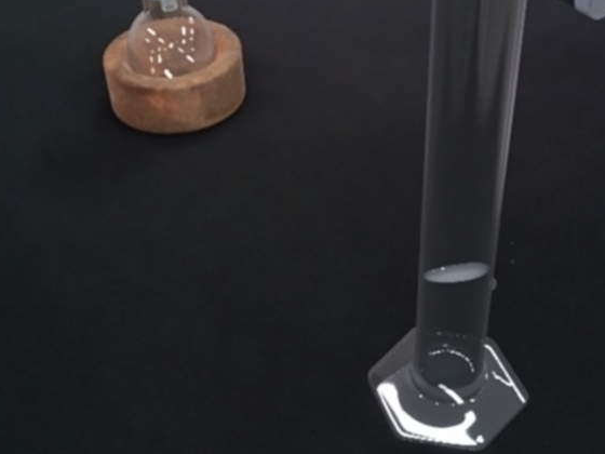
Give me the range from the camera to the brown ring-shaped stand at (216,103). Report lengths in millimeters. Maybe 515 mm.
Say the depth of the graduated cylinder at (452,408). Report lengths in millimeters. I'd say 360 mm.
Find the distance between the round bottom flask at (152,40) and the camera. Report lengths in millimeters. About 501 mm.
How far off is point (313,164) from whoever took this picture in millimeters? Around 493 mm.
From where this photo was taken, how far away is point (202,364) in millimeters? Roughly 393 mm from the viewpoint.
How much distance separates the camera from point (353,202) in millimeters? About 468 mm from the camera.
